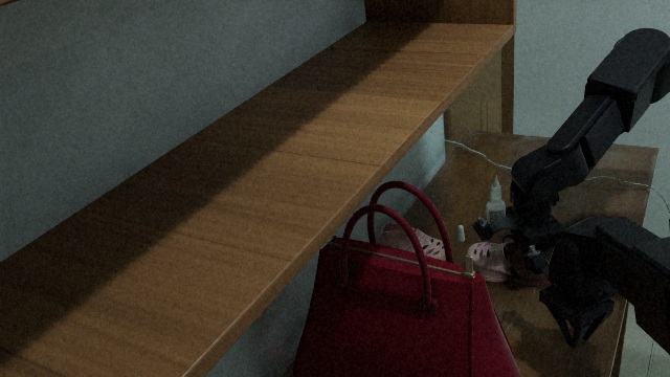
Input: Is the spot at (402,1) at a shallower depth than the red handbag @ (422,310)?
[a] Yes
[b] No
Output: b
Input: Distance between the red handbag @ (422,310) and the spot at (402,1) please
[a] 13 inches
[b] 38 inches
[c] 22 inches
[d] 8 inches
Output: c
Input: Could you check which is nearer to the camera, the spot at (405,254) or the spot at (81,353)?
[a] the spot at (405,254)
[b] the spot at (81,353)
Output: b
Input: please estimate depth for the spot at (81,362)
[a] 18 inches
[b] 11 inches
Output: a
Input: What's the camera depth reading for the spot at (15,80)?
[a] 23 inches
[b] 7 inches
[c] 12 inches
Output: a
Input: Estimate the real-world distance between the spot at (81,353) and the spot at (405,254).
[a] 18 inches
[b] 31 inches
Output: a
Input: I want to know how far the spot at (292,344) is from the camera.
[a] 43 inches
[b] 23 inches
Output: a
